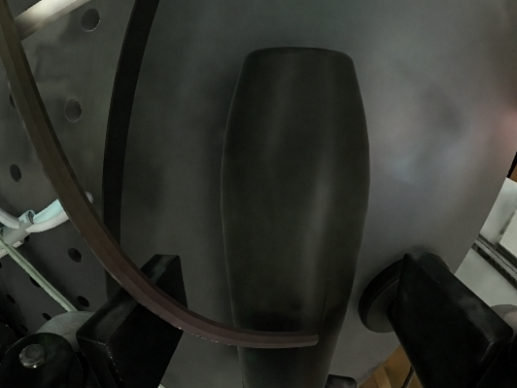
In the photo, the point at (35, 323) is found to the left of the gripper.
Ignoring sideways offset, the point at (297, 17) is ahead of the fingertips along the tool axis by 1.4 centimeters.
The alignment correction needed for the point at (297, 17) in the gripper's own frame is 0.3 centimeters to the right and 7.7 centimeters up.
Depth-wise, along the approach, the point at (35, 323) lies in front of the fingers by 0.7 centimeters.
